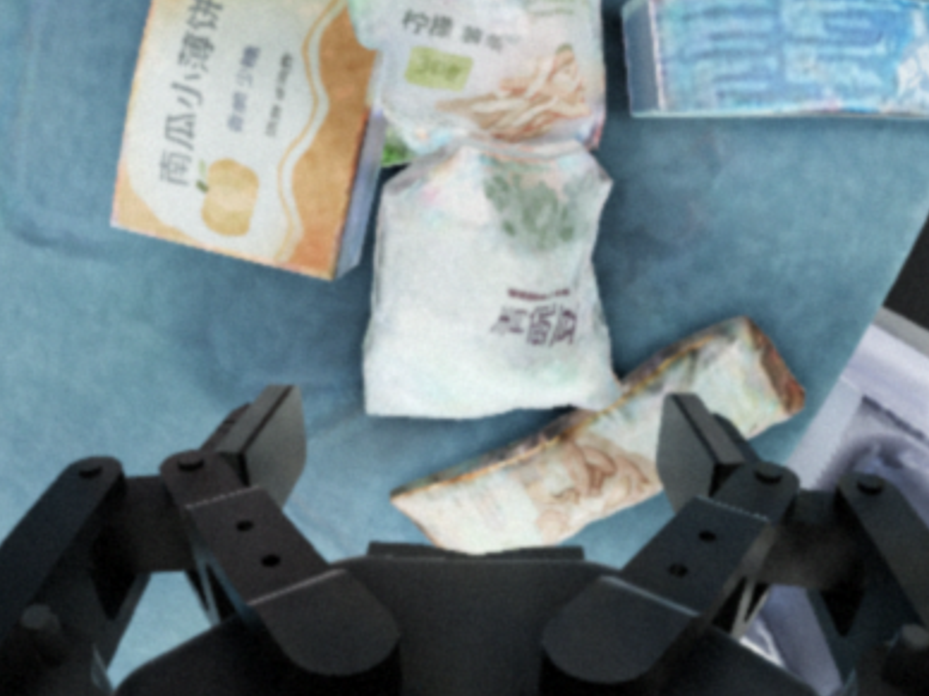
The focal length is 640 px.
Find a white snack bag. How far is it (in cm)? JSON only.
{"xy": [525, 283], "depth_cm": 22.2}
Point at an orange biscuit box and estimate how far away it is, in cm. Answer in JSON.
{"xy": [295, 132], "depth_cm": 21.4}
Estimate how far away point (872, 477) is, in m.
0.096
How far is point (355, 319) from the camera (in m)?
0.283
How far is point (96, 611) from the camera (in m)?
0.079
